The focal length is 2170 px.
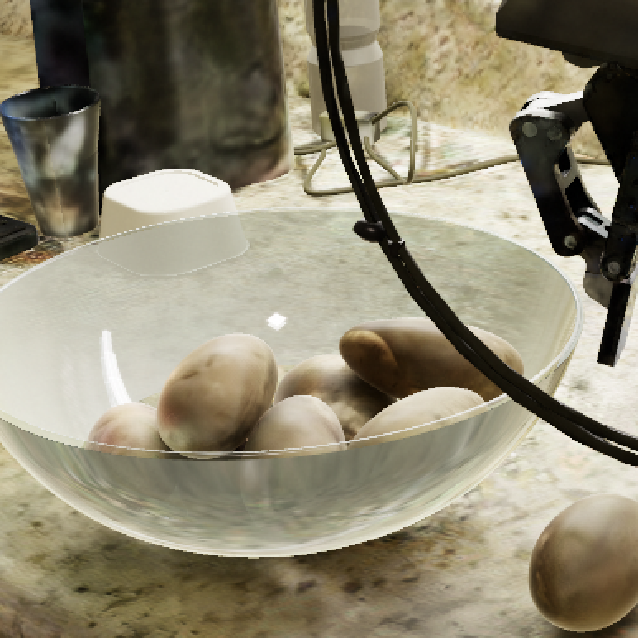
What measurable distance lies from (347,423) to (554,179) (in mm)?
232

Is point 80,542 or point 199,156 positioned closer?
point 80,542

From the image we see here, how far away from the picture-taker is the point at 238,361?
0.990 m

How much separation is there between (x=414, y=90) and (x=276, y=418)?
2.156 feet

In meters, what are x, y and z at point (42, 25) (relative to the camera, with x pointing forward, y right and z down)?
(1.505, -0.191, -0.203)

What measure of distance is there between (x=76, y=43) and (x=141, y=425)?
57.4cm

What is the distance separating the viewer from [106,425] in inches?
39.72

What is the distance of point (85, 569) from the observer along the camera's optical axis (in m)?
1.014

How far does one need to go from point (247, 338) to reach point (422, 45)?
603 millimetres

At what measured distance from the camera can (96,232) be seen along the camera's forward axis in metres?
1.431

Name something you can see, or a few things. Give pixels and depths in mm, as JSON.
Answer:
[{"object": "tapered container", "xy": [52, 184], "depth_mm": 1401}, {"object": "brown potato", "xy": [566, 587], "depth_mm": 896}]

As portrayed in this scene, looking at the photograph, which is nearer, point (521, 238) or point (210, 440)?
point (210, 440)

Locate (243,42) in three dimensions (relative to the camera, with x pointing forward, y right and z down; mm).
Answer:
(1457, -50, -185)

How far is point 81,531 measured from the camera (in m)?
1.049

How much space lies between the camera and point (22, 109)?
1.428 m

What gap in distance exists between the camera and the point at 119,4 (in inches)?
55.43

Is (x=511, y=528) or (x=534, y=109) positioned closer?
(x=534, y=109)

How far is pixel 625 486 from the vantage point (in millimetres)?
1050
